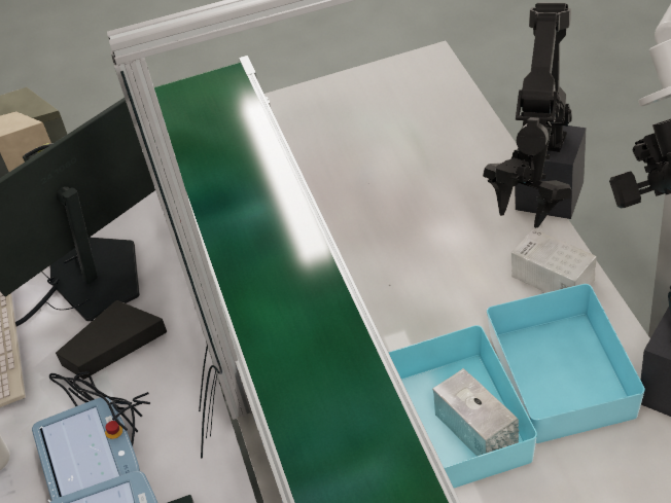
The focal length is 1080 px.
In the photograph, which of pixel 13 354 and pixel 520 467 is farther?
pixel 13 354

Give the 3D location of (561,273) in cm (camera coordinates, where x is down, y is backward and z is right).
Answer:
(4.8, -239.4, 50.4)

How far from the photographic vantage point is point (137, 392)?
2.541m

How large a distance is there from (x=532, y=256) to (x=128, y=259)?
1075mm

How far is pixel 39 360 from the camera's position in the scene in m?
2.653

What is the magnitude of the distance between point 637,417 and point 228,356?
848 millimetres

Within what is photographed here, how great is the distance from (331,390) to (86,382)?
0.718 meters

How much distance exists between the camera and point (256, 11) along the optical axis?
5.595 ft

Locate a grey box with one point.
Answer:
[462, 396]

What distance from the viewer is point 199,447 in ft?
7.887

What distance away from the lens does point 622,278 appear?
3493 millimetres

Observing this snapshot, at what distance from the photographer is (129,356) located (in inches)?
103.30

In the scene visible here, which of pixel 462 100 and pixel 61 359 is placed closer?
pixel 61 359

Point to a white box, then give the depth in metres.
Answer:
(570, 264), 2.408 metres

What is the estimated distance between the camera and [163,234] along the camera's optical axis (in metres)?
2.920

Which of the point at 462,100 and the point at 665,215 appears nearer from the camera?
the point at 665,215

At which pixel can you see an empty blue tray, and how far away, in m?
(548, 340), 2.366 m

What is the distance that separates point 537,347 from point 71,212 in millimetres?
1152

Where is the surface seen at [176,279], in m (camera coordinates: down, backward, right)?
(0.072, -2.790, -0.411)

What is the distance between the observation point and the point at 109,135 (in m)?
2.640
